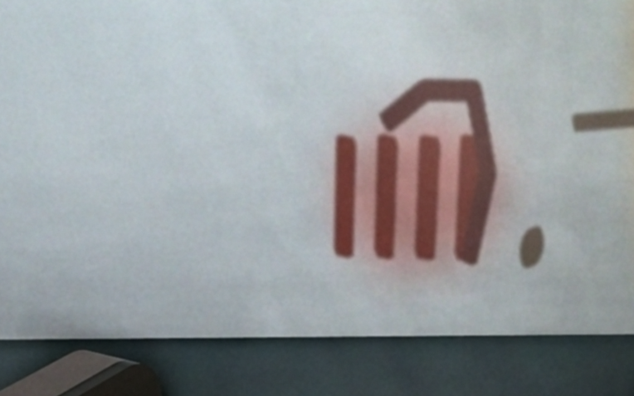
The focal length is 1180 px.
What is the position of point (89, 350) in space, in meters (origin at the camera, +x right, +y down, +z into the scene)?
(-0.022, 0.015, 0.115)

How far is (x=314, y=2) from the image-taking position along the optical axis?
10.4cm

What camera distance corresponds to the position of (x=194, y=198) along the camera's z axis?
10.8cm

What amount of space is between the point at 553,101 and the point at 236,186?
0.03m

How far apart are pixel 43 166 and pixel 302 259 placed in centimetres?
2.5

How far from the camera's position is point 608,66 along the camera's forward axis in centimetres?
10.5

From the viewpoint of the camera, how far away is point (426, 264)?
4.33 inches

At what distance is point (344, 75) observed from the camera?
10.5cm

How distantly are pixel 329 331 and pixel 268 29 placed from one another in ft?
0.10

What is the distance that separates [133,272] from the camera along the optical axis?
110mm

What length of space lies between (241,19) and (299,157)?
1.3cm

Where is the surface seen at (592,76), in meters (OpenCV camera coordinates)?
(0.025, -0.011, 0.105)

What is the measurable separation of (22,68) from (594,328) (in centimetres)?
5.8

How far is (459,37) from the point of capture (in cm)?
10.4

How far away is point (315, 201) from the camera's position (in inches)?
4.26

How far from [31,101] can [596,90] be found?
0.165 feet

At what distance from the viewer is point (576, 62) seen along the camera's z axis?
0.10 meters

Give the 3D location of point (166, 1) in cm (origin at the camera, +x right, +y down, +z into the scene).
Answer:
(-1.3, -1.7, 10.4)
